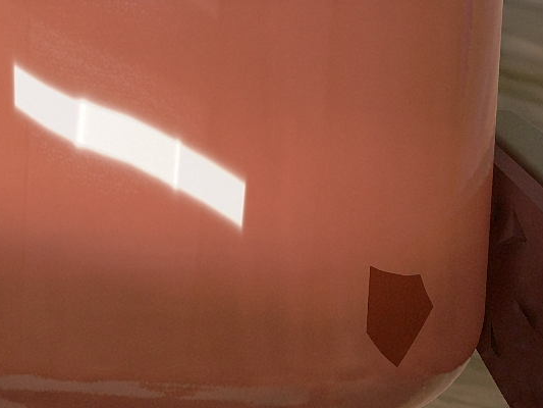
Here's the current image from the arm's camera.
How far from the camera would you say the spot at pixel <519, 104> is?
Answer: 171 mm
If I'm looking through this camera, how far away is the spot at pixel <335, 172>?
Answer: 40 mm
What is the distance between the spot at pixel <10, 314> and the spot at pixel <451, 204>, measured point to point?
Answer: 28 mm
